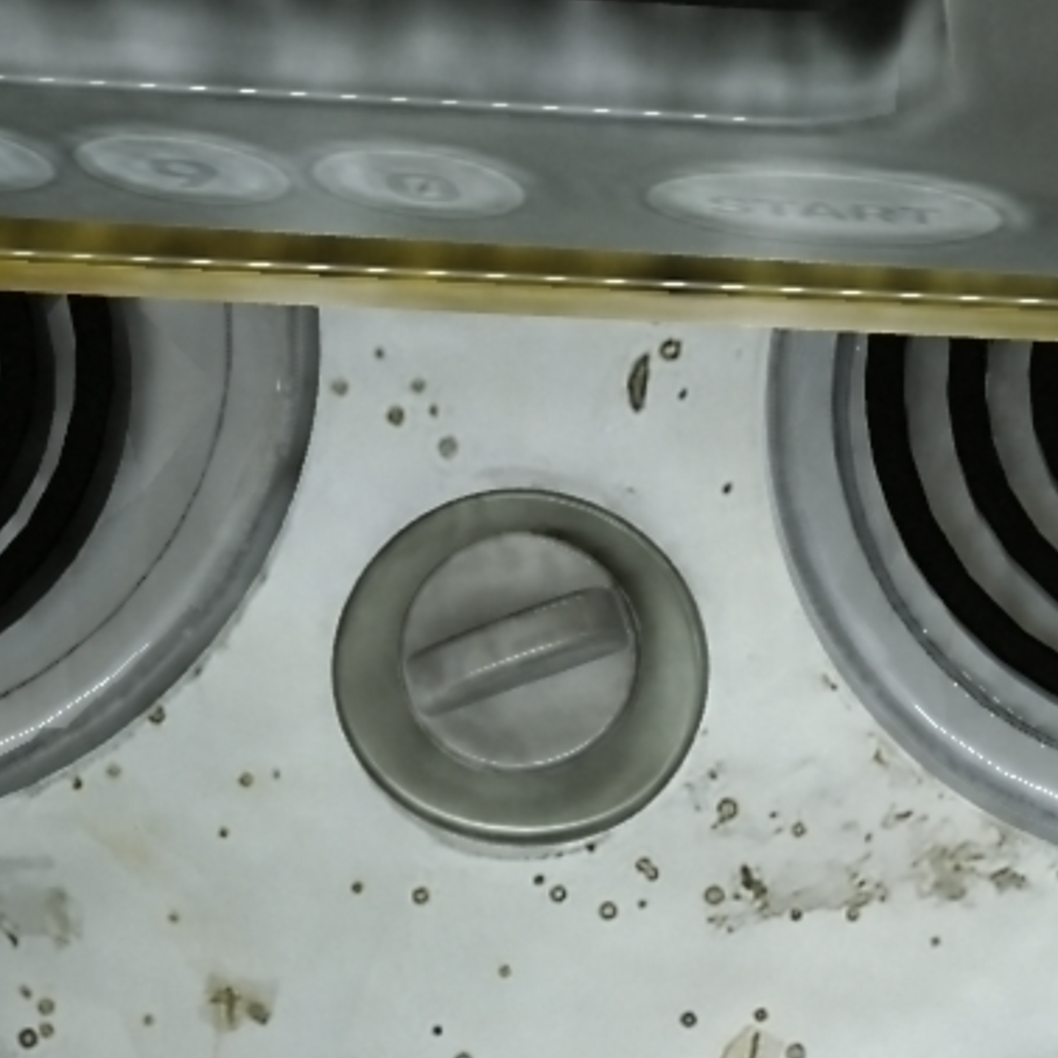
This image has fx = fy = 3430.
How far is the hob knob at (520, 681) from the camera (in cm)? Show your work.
Physical span ≈ 3.5 cm
Edge pixels: (520, 531), (520, 777)
Apparent span = 777 − 531 = 246 px
Distance = focal length × physical span / apparent span = 3430 × 3.5 / 246 = 48.8 cm
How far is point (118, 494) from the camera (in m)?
0.501
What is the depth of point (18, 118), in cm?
22.9
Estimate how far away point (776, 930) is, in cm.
49.8
